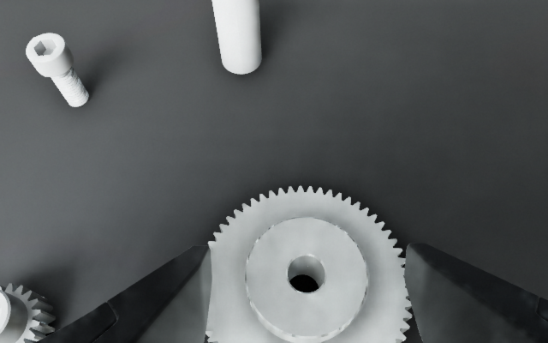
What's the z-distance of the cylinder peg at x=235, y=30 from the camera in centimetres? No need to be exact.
The distance from the camera to the cylinder peg at x=235, y=30 comes out to 16cm.
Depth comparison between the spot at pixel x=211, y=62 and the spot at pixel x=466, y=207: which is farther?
Of the spot at pixel x=211, y=62 and the spot at pixel x=466, y=207, the one with the larger depth is the spot at pixel x=211, y=62.
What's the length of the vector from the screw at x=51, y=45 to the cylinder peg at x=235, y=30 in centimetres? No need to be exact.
The actual distance between the screw at x=51, y=45 and the cylinder peg at x=235, y=30 is close to 6cm.
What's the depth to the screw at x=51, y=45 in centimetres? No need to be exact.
The range from the camera to the screw at x=51, y=45 is 16cm.
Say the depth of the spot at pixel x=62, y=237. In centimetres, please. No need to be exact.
Looking through the camera, the spot at pixel x=62, y=237 is about 15cm away.
